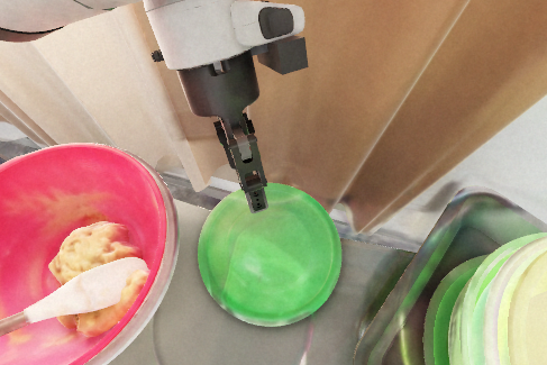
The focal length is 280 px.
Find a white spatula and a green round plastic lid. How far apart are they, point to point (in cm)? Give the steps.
White spatula: at (92, 282), depth ~ 30.2 cm
Green round plastic lid: at (270, 245), depth ~ 38.4 cm
Difference in the image plane ~ 19.7 cm
Depth difference = 38.4 - 30.2 = 8.2 cm
Straight-line distance = sqrt(difference in the image plane**2 + depth difference**2) = sqrt(19.7**2 + 8.2**2) = 21.3 cm
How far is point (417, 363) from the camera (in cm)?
32.4
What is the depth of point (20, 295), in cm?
33.6
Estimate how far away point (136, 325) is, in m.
0.258
